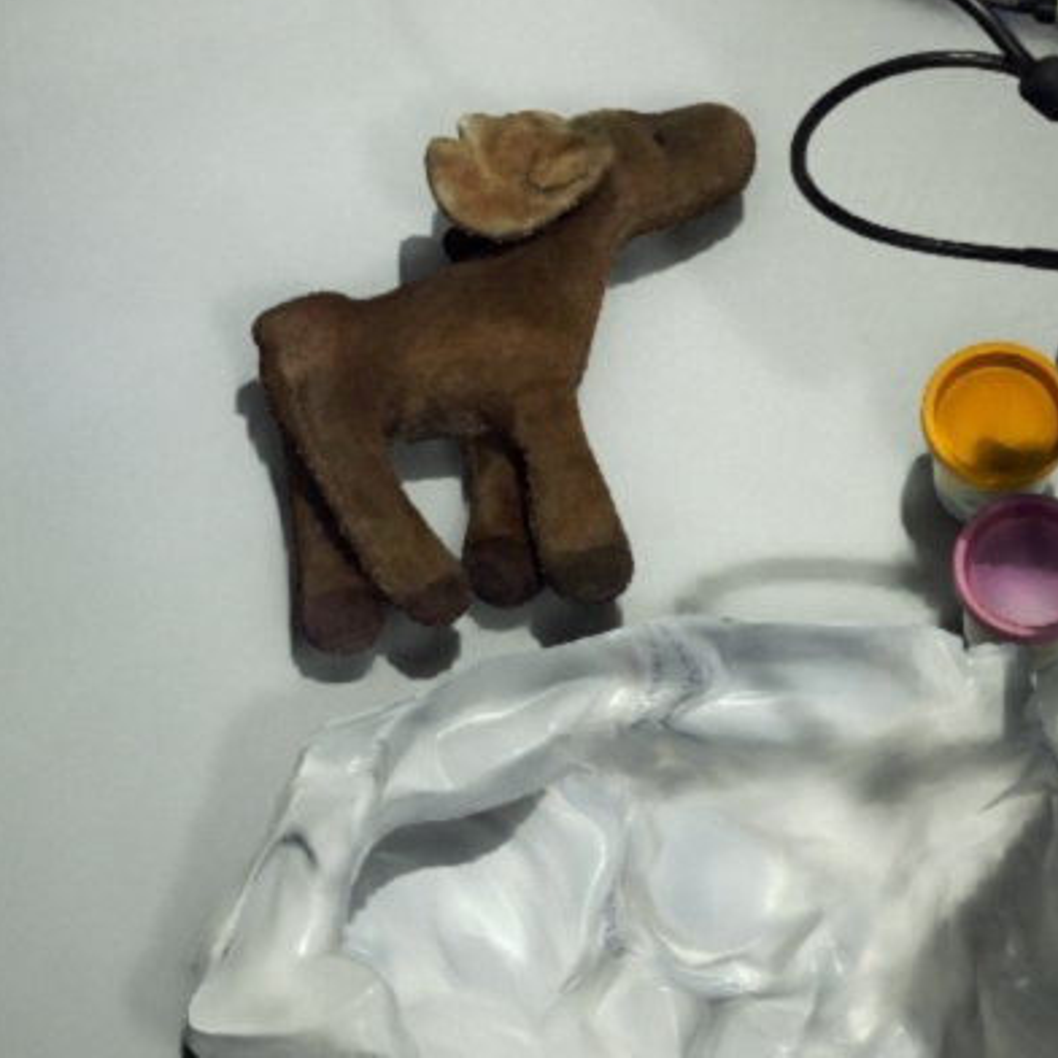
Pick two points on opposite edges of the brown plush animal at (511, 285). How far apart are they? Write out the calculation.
True span ≈ 16.9 cm
Edges: (482, 113), (564, 598)
Apparent span = √((564 − 482)² + (598 − 113)²) = 492 px
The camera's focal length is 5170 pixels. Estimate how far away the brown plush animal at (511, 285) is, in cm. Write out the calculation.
Depth = focal length × true span ÷ apparent span = 5170 × 16.9 ÷ 492 = 177.6 cm
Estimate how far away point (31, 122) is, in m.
1.816
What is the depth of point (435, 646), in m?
1.728
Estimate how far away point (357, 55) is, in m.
1.822
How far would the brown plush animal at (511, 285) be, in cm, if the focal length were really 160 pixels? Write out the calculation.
Depth = focal length × true span ÷ apparent span = 160 × 16.9 ÷ 492 = 5.5 cm
